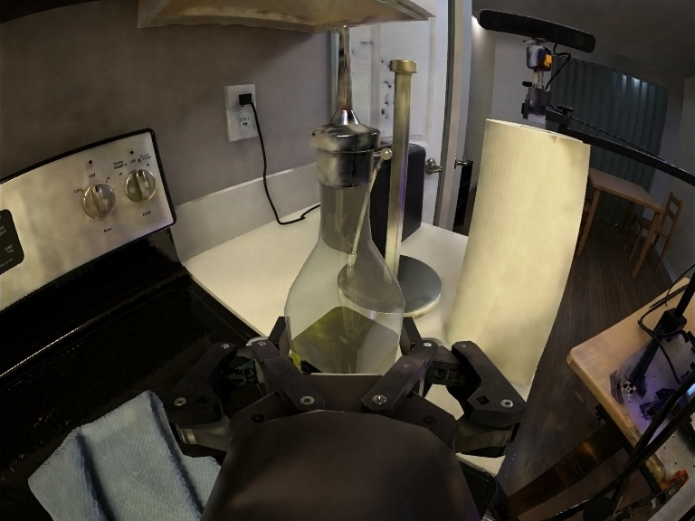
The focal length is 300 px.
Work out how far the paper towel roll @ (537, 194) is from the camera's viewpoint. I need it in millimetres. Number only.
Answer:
230
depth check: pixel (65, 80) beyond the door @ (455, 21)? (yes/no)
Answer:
No.
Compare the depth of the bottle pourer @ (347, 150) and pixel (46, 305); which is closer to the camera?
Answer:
bottle pourer @ (347, 150)
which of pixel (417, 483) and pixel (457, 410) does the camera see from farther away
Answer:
pixel (457, 410)
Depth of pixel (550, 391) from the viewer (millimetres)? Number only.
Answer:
1226
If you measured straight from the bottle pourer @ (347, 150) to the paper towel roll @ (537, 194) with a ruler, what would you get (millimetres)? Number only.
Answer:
204
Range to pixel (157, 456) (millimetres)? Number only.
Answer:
215
